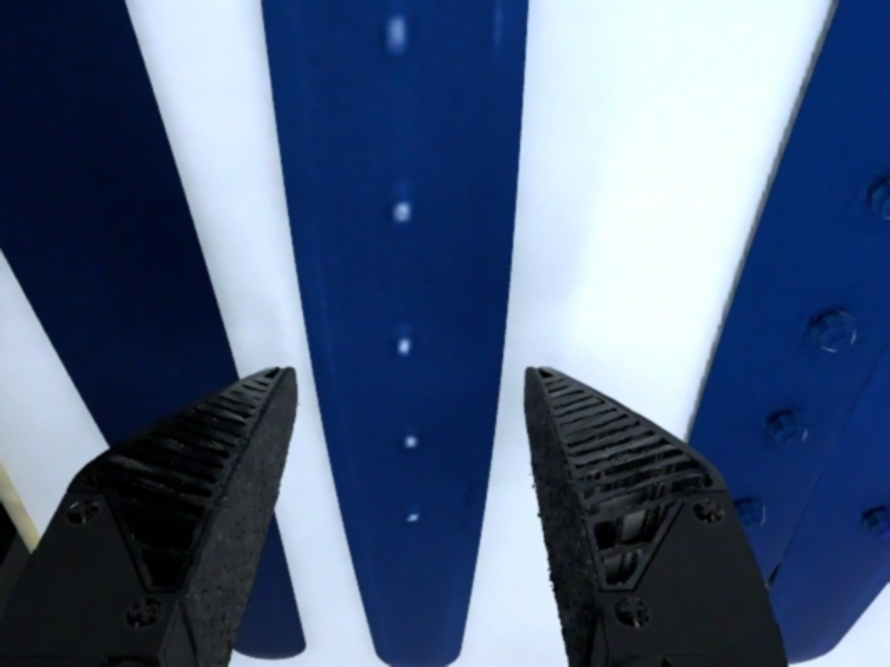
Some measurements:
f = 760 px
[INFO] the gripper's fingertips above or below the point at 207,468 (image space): Above
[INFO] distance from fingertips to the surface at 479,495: 6.3 cm
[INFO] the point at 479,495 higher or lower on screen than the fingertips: Lower
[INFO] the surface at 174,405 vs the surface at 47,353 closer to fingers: The surface at 174,405
